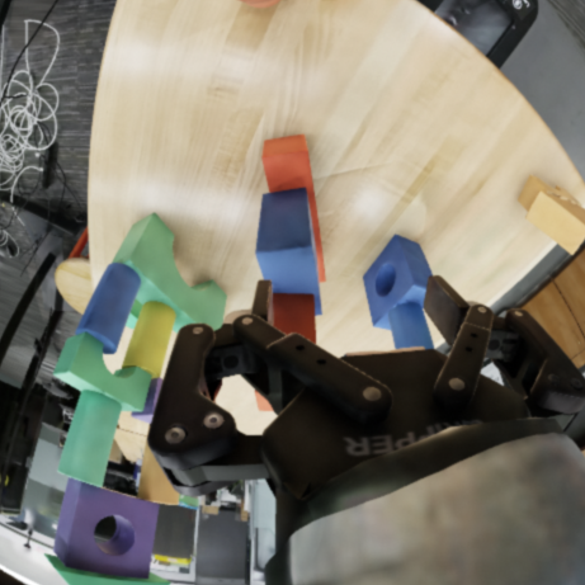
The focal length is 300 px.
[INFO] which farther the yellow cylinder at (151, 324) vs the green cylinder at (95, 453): the yellow cylinder
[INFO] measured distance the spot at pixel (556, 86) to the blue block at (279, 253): 170.1 cm
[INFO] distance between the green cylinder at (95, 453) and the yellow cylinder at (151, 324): 13.4 cm
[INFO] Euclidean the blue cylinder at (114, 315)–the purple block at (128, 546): 20.0 cm
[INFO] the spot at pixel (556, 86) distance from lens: 80.6 cm
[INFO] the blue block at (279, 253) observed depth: 19.0 cm
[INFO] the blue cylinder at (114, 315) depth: 21.7 cm
